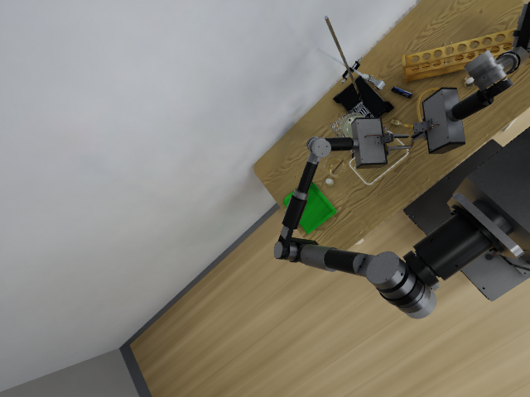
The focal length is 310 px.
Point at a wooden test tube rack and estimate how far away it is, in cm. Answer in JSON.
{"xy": [421, 66], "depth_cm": 119.6}
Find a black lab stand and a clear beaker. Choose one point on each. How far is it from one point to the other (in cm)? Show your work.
Black lab stand: pixel (356, 94), depth ≈ 133.2 cm
Clear beaker: pixel (334, 171), depth ≈ 131.7 cm
Difference in the image plane ≈ 34.6 cm
Depth difference = 133.2 − 131.7 = 1.5 cm
Total distance = √(difference in the image plane² + depth difference²) = √(34.6² + 1.5²) = 34.6 cm
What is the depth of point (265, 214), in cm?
220.0
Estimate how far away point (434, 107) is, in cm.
82.7
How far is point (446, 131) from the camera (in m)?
0.78
